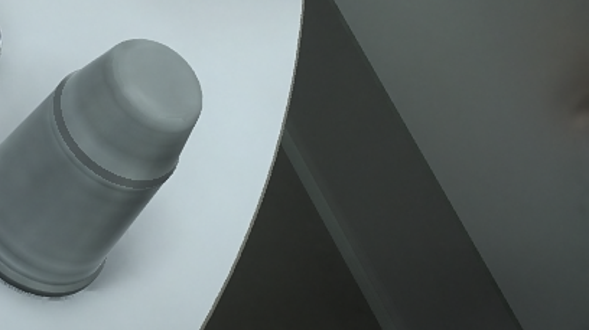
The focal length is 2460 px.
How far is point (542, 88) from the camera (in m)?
1.69
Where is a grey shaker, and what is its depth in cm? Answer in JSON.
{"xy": [126, 114], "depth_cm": 61.3}
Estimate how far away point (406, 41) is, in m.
1.78
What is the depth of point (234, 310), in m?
1.74
